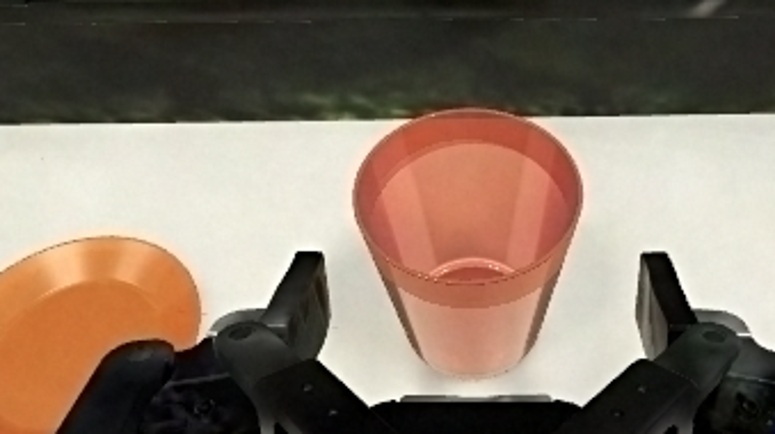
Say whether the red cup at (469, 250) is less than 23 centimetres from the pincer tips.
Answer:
yep
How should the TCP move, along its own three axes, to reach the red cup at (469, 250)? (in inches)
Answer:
left by 0.3 inches, down by 1.7 inches, forward by 3.4 inches
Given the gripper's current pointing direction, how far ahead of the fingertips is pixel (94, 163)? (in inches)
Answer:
about 5.7 inches
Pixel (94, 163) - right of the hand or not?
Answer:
nope
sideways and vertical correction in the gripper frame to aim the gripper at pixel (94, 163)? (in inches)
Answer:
left by 7.7 inches, down by 0.9 inches
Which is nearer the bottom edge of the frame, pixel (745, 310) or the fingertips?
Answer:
pixel (745, 310)
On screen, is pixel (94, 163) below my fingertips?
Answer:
nope
